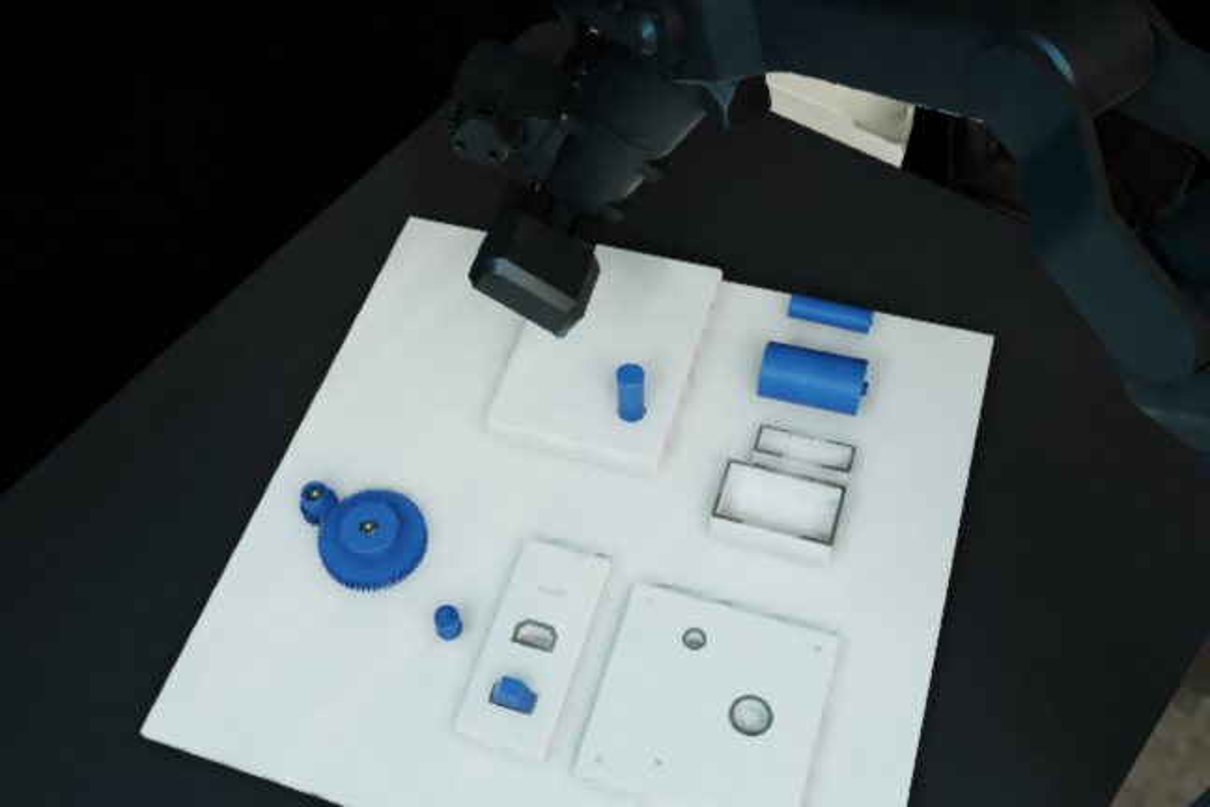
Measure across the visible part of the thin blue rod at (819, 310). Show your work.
Actual size: about 5.0 cm
Edge pixels: (788, 304), (871, 322)
Apparent size = sqrt((871 - 788)^2 + (322 - 304)^2) = 85 px
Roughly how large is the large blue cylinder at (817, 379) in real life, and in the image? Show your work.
Actual size: about 6.0 cm
Edge pixels: (760, 368), (865, 389)
Apparent size = sqrt((865 - 760)^2 + (389 - 368)^2) = 107 px
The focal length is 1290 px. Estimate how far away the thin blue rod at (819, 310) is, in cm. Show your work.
Distance from the camera = focal length * actual size / apparent size = 1290 * 5.0 / 85 = 75.9 cm
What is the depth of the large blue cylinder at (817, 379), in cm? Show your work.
Distance from the camera = focal length * actual size / apparent size = 1290 * 6.0 / 107 = 72.3 cm
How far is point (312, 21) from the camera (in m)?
1.430
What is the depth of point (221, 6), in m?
1.300
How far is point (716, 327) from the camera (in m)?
0.803
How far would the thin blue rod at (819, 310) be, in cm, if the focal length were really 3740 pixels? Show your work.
Distance from the camera = focal length * actual size / apparent size = 3740 * 5.0 / 85 = 220.0 cm
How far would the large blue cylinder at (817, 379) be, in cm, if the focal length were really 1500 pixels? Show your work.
Distance from the camera = focal length * actual size / apparent size = 1500 * 6.0 / 107 = 84.1 cm
